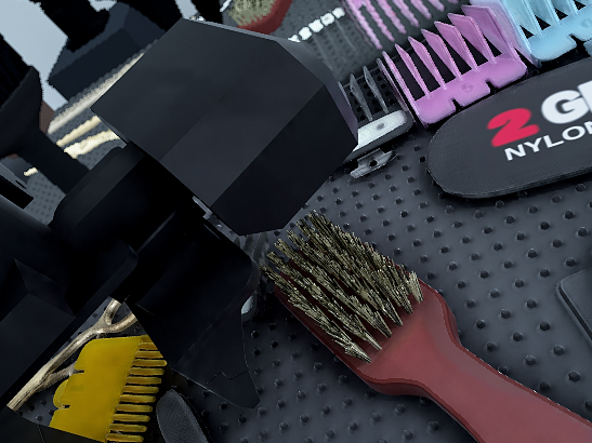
Question: Checking: how far is the pink clipper guard @ (423,108) from my camera right now, in cm? Roughly is fine.
Answer: About 22 centimetres

Question: Let me know the depth of the yellow clipper guard @ (104,388). I need it in cm. Roughly is fine.
Answer: About 20 centimetres

Question: the depth at the surface at (378,263), in cm? Roughly is fine.
Answer: About 16 centimetres

Question: Tell me the distance from the camera to the surface at (541,226). I need it in cm. Roughly is fine.
Answer: About 16 centimetres

Question: How far from the camera would you say the black clipper guard @ (377,128) is, in cm? Roughly is fine.
Answer: About 22 centimetres

Question: Would the surface at (377,439) be more than 11 centimetres from the camera in this shot? Write 1 for yes and 0 for no.
Answer: 1

Question: Kindly provide the distance between the reddish-brown bristle brush @ (403,329) and the pink clipper guard @ (423,108). I need it in cm. Roughly is fine.
Answer: About 11 centimetres

Question: Determine whether the surface at (42,16) is positioned farther from the camera than the reddish-brown bristle brush @ (403,329). Write 1 for yes and 0 for no.
Answer: 1

